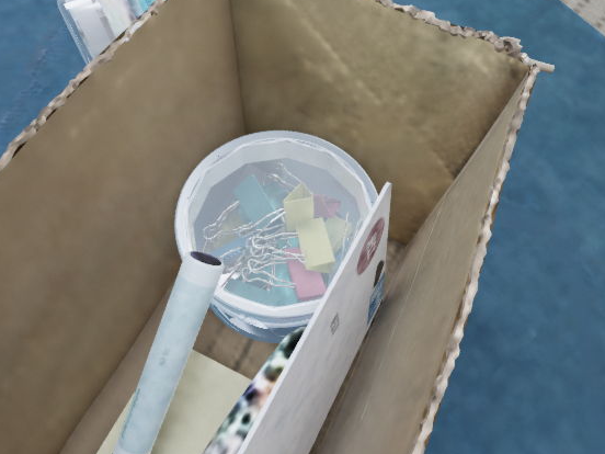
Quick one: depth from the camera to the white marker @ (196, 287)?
Approx. 176 millimeters
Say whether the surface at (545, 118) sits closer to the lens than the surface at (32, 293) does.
No
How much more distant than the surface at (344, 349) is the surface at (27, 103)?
Approx. 109 millimeters
